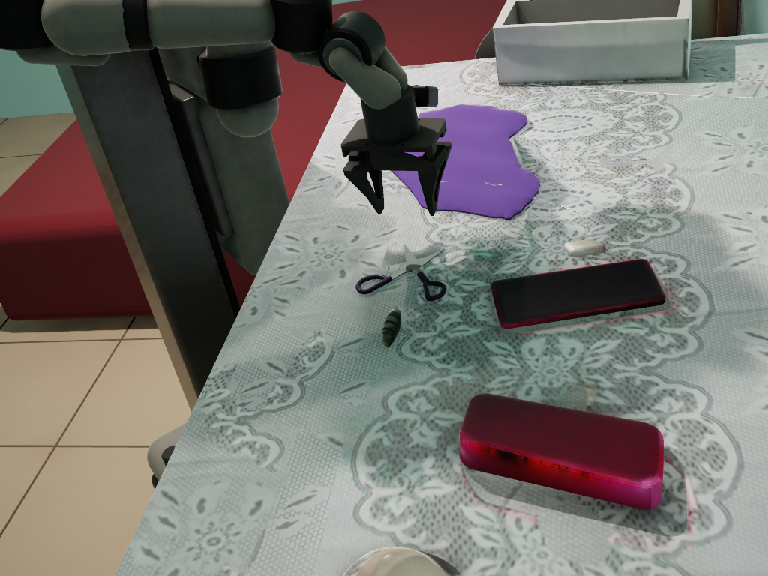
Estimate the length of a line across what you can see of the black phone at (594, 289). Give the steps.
Physical span ≈ 17.1 cm
Edge pixels: (495, 305), (658, 279)
Span in pixels = √((658 - 495)² + (305 - 279)²) = 165 px
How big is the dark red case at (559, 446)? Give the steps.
Physical span ≈ 16.7 cm
Edge pixels: (462, 424), (662, 470)
Span in pixels = √((662 - 462)² + (470 - 424)²) = 205 px
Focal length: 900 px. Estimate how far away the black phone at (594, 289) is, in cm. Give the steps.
Depth = focal length · physical span / span in pixels = 900 · 17.1 / 165 = 93.3 cm
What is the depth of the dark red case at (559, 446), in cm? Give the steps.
Depth = focal length · physical span / span in pixels = 900 · 16.7 / 205 = 73.3 cm
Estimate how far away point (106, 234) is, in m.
2.213
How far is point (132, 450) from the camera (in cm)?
200.8
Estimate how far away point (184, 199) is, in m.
1.273
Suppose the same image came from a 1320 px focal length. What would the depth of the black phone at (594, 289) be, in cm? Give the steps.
Depth = focal length · physical span / span in pixels = 1320 · 17.1 / 165 = 136.8 cm
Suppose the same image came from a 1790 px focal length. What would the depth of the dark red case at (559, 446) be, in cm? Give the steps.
Depth = focal length · physical span / span in pixels = 1790 · 16.7 / 205 = 145.8 cm
